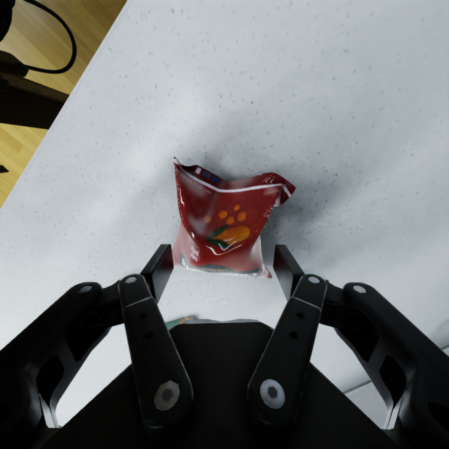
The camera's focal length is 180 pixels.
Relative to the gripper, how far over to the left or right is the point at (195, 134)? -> Left 1.2 in.
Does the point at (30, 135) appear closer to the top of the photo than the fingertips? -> Yes.
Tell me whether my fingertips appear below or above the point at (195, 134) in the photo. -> Below.
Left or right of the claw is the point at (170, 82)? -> Left.
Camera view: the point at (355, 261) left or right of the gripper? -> Right.
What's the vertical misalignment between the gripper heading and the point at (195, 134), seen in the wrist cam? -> Up 3.5 in.
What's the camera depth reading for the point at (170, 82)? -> About 6.8 in.
